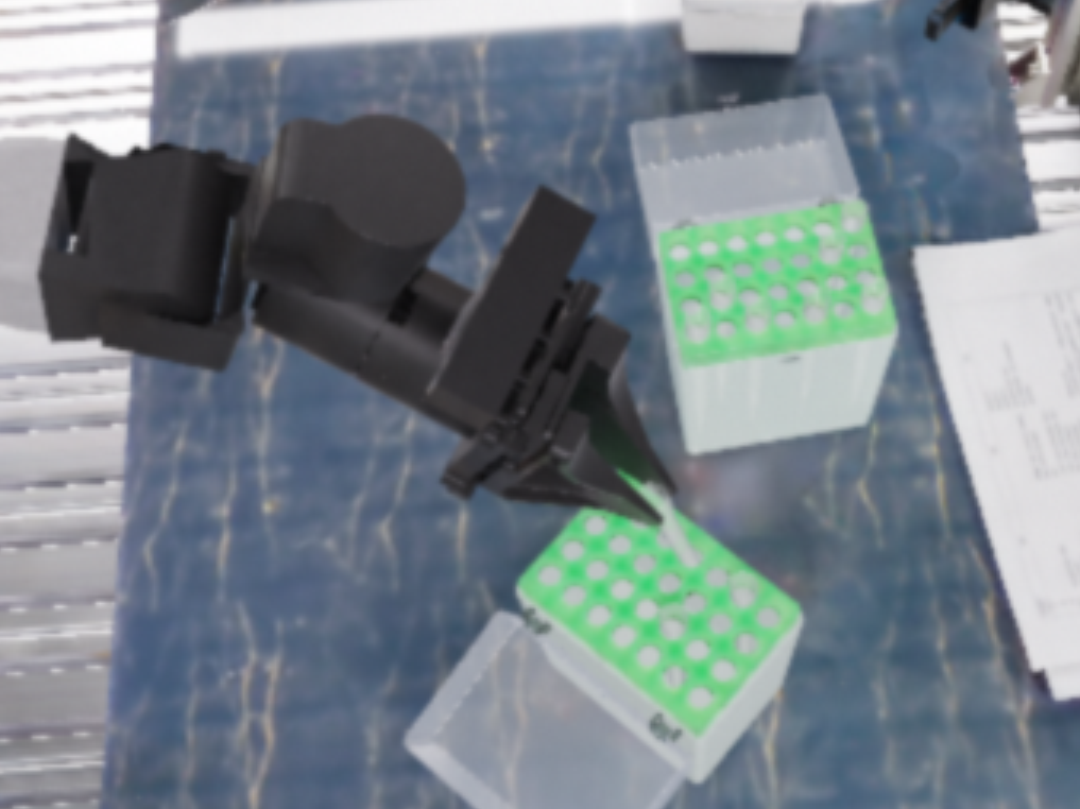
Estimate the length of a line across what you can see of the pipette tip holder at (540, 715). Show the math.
Physical span ≈ 14.4 cm
Opposite edges: (509, 611), (706, 774)
Apparent span = √((706 − 509)² + (774 − 611)²) = 256 px
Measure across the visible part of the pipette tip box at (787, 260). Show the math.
Physical span ≈ 12.4 cm
Opposite edges: (659, 284), (875, 245)
Apparent span = √((875 − 659)² + (284 − 245)²) = 219 px
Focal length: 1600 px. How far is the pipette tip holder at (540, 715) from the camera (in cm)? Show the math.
Depth = focal length × physical span ÷ apparent span = 1600 × 14.4 ÷ 256 = 90.0 cm
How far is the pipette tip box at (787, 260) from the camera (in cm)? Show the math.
Depth = focal length × physical span ÷ apparent span = 1600 × 12.4 ÷ 219 = 90.6 cm
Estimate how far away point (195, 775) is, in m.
0.92
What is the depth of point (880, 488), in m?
0.99
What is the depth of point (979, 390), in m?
1.01
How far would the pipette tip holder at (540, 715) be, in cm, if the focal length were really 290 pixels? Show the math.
Depth = focal length × physical span ÷ apparent span = 290 × 14.4 ÷ 256 = 16.3 cm
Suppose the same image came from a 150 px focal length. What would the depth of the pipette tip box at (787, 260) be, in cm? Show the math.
Depth = focal length × physical span ÷ apparent span = 150 × 12.4 ÷ 219 = 8.5 cm
